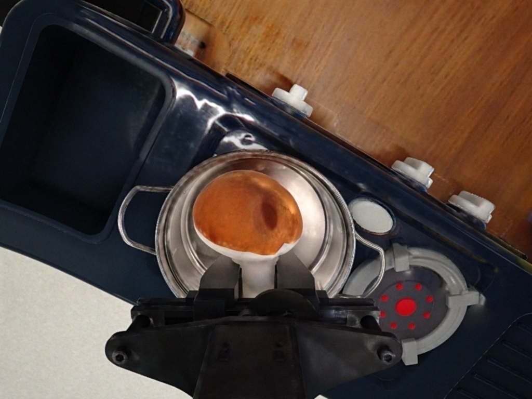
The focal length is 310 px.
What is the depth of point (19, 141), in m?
0.188
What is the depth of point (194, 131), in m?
0.175
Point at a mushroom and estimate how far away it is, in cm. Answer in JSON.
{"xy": [223, 214], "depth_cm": 12.1}
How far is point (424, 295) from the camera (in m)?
0.200
